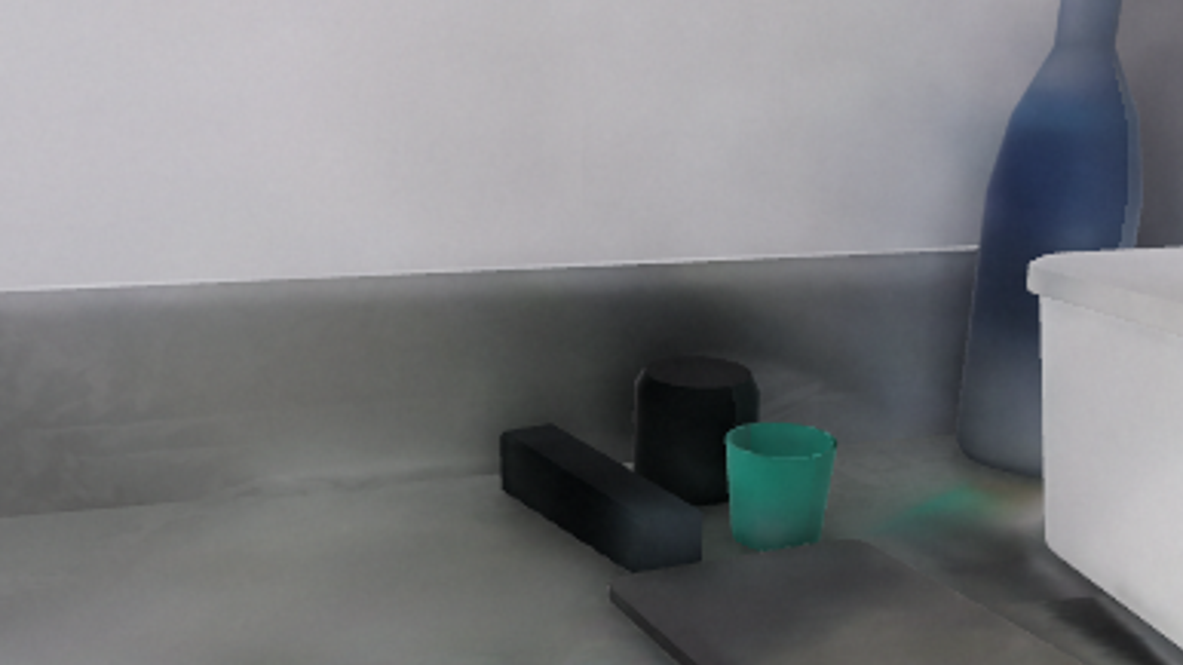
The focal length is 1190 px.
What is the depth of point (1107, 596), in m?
0.532
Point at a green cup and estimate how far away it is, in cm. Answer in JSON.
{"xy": [798, 473], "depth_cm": 55.4}
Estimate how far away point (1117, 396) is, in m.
0.505
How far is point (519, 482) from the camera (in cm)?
62.0
